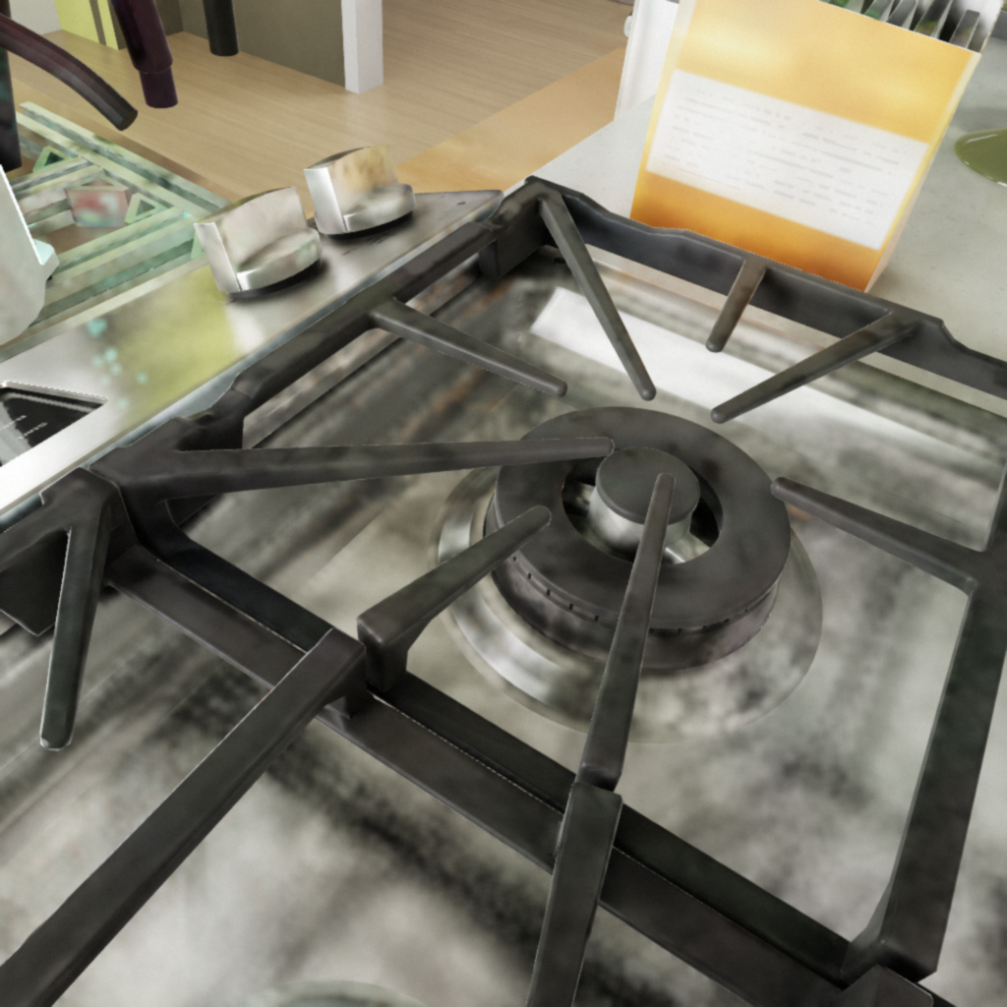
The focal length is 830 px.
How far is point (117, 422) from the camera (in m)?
0.292
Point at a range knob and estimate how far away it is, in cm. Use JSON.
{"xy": [287, 254], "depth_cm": 36.9}
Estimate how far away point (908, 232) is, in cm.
51.7
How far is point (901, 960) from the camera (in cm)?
18.1
